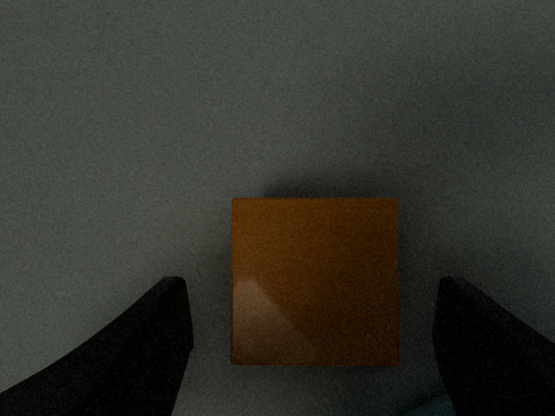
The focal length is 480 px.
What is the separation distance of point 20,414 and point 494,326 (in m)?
0.084

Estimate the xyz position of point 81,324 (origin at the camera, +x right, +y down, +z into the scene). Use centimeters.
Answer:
(-6.2, 3.7, 15.5)

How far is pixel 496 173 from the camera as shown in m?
0.147

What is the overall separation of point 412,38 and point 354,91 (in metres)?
0.025

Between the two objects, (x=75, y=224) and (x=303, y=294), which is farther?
(x=75, y=224)

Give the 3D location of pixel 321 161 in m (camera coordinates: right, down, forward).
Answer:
(0.014, -0.015, 0.152)

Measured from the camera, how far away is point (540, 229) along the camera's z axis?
5.74 inches

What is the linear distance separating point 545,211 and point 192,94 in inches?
4.64

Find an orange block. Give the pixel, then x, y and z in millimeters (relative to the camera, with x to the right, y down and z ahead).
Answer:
(338, 256), at (14, 11, 111)

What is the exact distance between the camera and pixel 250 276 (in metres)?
0.112

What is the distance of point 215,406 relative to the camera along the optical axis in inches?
5.95

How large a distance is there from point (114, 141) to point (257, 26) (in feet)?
0.195

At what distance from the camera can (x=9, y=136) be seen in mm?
160

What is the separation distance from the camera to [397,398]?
0.482 ft

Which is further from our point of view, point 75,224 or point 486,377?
point 75,224

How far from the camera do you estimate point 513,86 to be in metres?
0.148

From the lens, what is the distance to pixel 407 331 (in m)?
0.148
